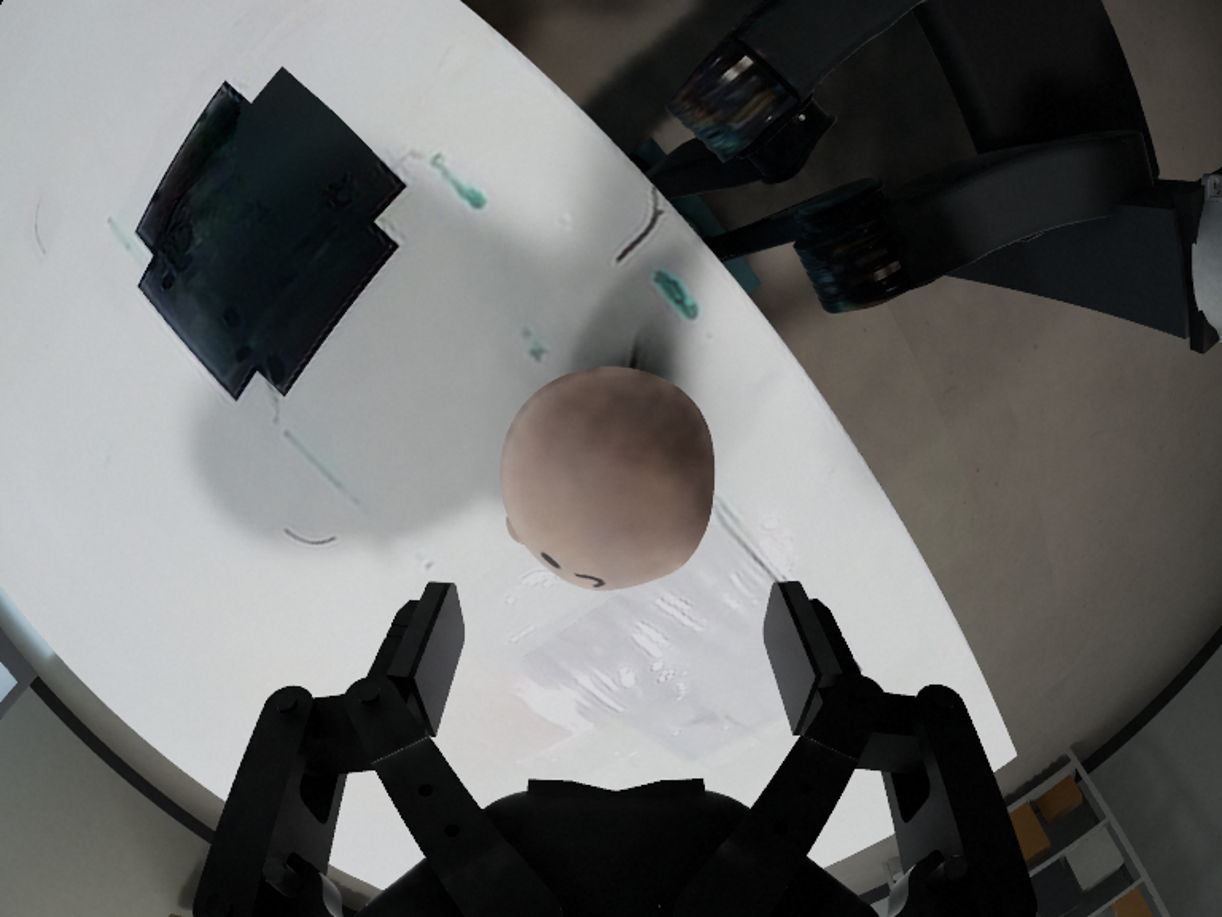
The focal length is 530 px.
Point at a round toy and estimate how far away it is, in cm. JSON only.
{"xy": [634, 452], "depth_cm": 17.7}
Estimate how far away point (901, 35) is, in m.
0.706
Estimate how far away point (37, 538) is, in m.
0.284
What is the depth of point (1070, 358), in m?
0.972
